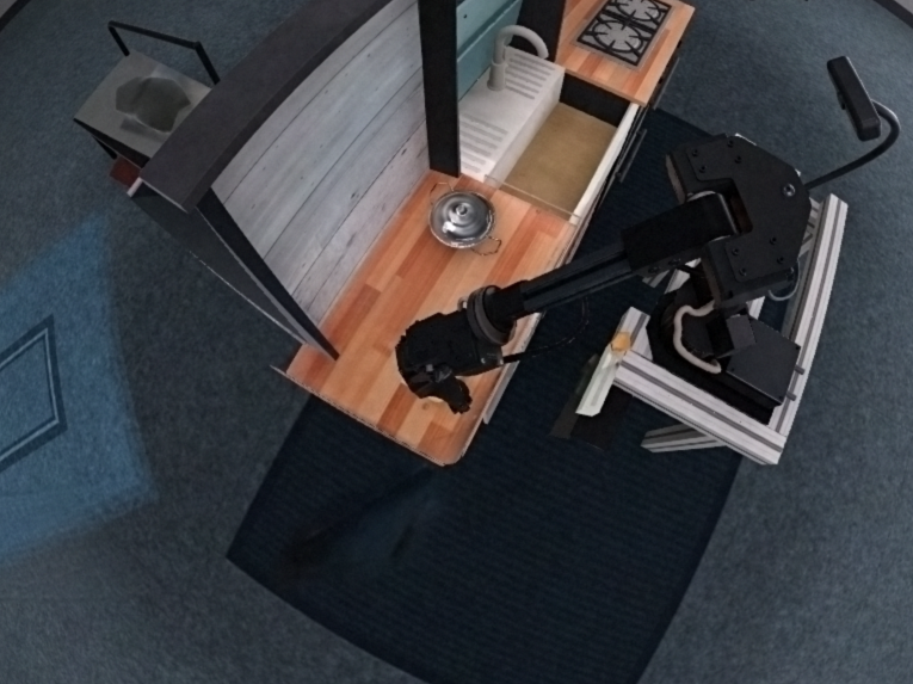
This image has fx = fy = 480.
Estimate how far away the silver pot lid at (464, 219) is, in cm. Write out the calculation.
Real size ~ 9.1 cm
Edges: (429, 219), (495, 219)
Size in the image = 495 - 429 = 66 px
Depth = focal length * real size / size in the image = 480 * 9.1 / 66 = 66.2 cm
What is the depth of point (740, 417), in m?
0.574
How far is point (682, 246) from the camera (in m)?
0.272
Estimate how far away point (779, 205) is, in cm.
24.8
